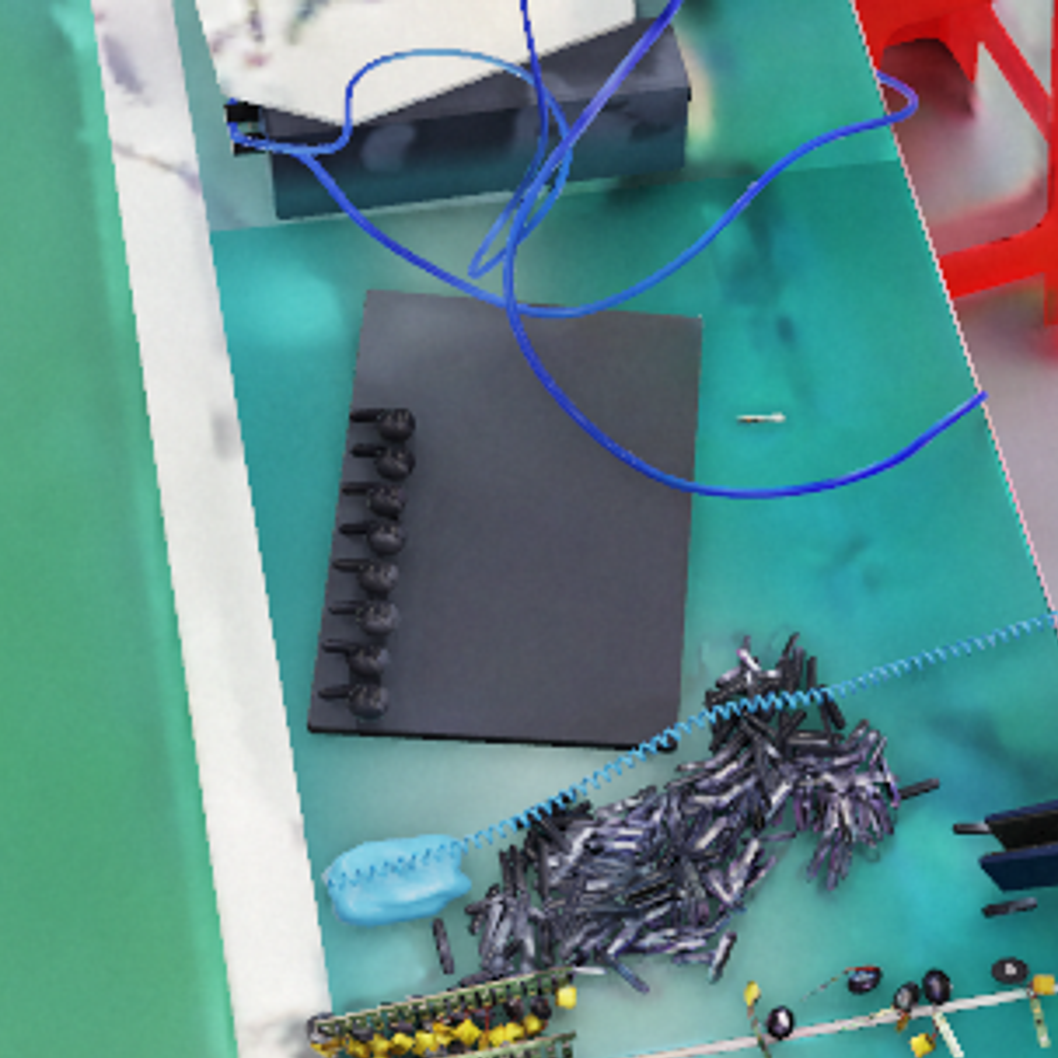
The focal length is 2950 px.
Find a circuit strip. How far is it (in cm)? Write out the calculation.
Pixel: (549, 982)
Endpoints: (311, 1046), (576, 998)
Span in pixels = sqrt((576 - 311)**2 + (1046 - 998)**2) = 269 px
Physical span ~ 12.5 cm
Depth = focal length * physical span / span in pixels = 2950 * 12.5 / 269 = 137.1 cm
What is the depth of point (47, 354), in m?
1.595
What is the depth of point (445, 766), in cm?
147.0
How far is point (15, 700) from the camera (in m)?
1.477
